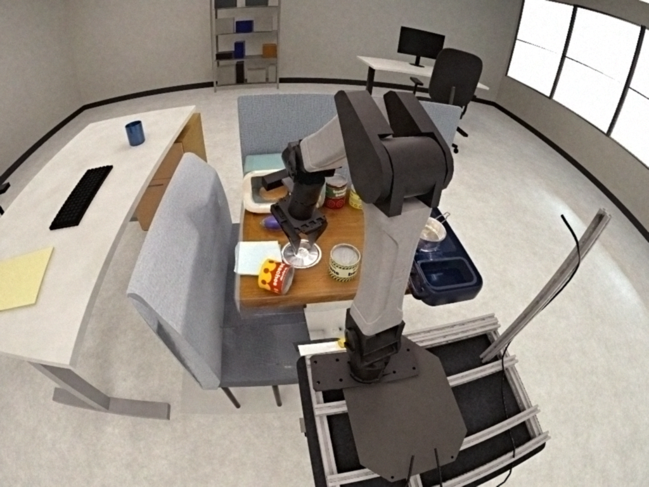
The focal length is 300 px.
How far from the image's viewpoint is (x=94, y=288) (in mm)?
554

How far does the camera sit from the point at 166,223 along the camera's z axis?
616 mm

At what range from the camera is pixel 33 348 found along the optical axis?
405 mm

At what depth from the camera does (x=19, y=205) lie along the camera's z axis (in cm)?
75.2

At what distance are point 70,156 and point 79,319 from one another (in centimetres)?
107.5

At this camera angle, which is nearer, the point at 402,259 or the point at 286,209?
the point at 402,259

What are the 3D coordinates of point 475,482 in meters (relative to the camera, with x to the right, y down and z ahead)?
(0.286, 0.452, 0.380)

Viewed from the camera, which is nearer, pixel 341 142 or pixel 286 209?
pixel 341 142

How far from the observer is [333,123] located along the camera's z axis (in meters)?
0.353

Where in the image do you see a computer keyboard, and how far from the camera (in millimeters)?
(70, 208), 720 millimeters

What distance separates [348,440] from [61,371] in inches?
37.85

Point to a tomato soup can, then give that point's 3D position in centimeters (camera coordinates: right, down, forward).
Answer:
(333, 196), at (2.6, -13.4, 83.2)

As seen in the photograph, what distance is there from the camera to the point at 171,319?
18.99 inches

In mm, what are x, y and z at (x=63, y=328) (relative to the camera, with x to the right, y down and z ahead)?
(-582, 189, 461)

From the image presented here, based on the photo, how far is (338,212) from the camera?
0.858 m

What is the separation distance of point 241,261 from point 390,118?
497mm

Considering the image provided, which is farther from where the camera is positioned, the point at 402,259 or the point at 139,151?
the point at 139,151

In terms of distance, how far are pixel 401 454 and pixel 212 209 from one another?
75.2cm

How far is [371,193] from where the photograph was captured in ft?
0.891
